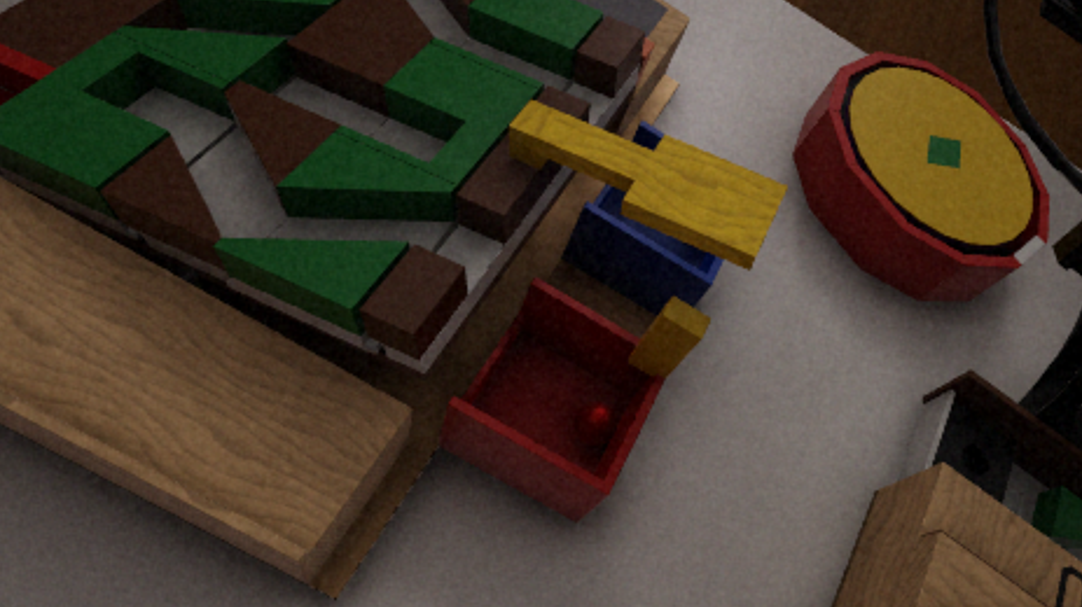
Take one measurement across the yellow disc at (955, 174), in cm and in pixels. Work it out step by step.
Real span: about 12.4 cm
Opposite edges: (862, 81), (1016, 235)
Span in pixels = sqrt((1016 - 862)^2 + (235 - 81)^2) = 218 px
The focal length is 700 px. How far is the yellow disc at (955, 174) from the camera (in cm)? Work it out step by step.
Depth = focal length * real span / span in pixels = 700 * 12.4 / 218 = 39.8 cm
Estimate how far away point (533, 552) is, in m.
0.270
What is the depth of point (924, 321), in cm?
39.7
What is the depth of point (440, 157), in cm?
23.6
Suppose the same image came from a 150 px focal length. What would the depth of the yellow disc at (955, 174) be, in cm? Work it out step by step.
Depth = focal length * real span / span in pixels = 150 * 12.4 / 218 = 8.5 cm
